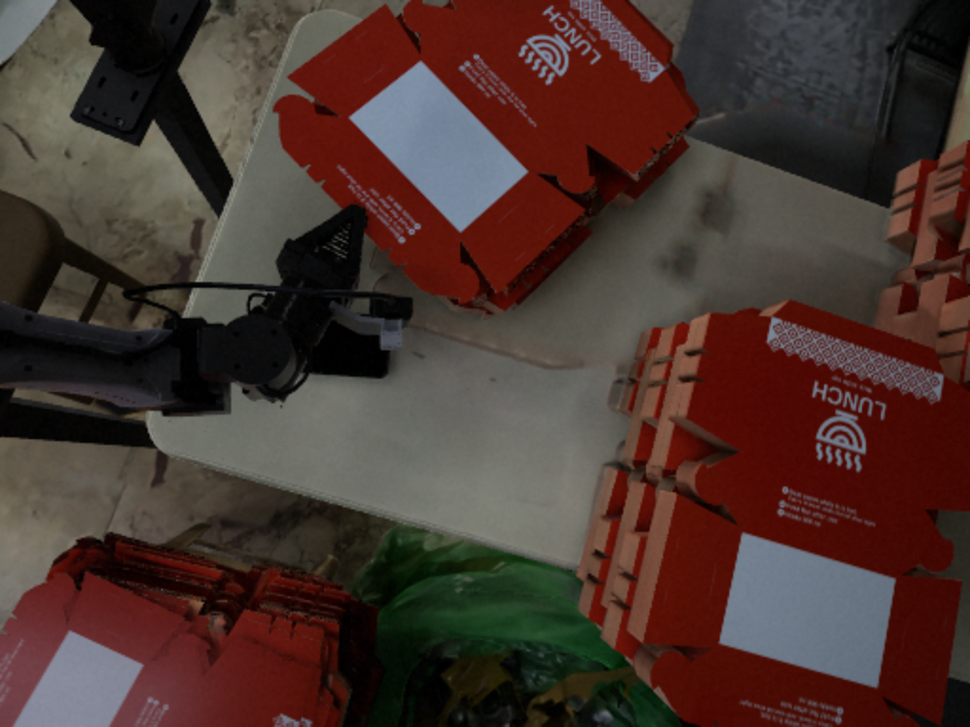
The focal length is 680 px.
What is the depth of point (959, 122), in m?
1.376
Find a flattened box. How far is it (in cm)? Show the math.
Pixel: (550, 86)
Endpoints: (403, 14), (578, 215)
Apparent size = √((578 − 403)² + (215 − 14)²) = 267 px
Real size ≈ 28.1 cm
Depth = focal length × real size ÷ apparent size = 680 × 28.1 ÷ 267 = 71.6 cm
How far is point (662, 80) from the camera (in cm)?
76.1
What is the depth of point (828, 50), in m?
1.836
